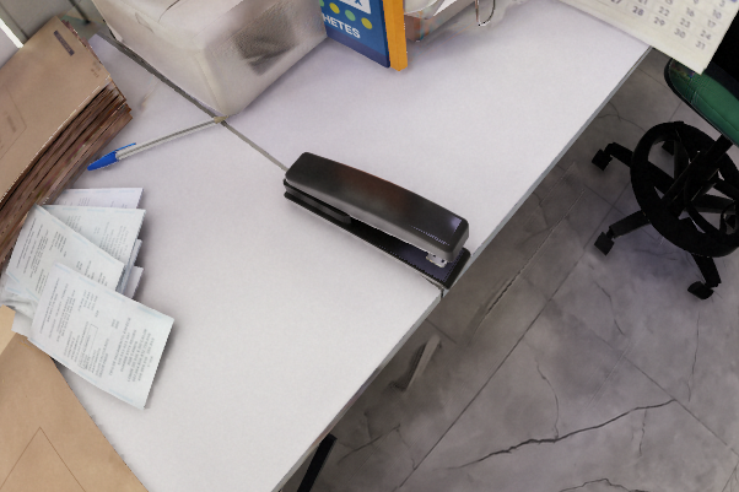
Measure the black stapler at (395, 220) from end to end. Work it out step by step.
Physical size ≈ 15.3 cm
Endpoints: (293, 163), (468, 261)
Size in pixels = √((468 - 293)² + (261 - 163)²) = 201 px
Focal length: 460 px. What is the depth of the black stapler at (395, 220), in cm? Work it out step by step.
Depth = focal length · physical size / size in pixels = 460 · 15.3 / 201 = 35.0 cm
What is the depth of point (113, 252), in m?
0.347
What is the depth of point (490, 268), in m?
1.240
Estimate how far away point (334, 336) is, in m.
0.343
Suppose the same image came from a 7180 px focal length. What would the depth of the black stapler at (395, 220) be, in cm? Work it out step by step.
Depth = focal length · physical size / size in pixels = 7180 · 15.3 / 201 = 546.5 cm
